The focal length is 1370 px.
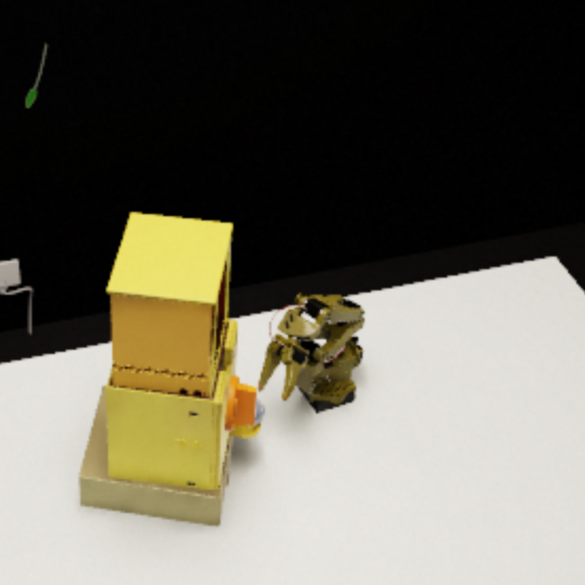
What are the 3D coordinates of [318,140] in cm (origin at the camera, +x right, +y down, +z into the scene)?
(6.9, -40.1, 364.5)

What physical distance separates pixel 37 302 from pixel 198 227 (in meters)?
1.654

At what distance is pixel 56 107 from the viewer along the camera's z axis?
3.286 m

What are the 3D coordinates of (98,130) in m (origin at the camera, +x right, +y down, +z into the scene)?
(-0.479, -0.401, 3.372)

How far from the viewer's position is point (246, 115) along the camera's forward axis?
3.507 metres

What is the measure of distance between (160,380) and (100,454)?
0.252m

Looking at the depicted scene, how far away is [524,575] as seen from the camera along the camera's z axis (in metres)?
2.220

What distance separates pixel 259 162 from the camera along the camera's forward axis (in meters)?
3.618

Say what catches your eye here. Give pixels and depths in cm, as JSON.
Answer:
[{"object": "rectangular block", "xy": [183, 503], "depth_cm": 222.3}, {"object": "yellow vending machine", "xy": [179, 363], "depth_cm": 205.0}]

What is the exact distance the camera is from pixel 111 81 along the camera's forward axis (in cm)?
329.6

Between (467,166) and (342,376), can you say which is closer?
(342,376)

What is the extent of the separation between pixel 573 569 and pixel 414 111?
1.735 metres

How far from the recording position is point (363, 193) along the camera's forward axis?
12.537 ft

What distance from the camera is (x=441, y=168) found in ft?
12.682

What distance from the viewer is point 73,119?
3326 mm

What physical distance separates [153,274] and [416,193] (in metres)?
1.987
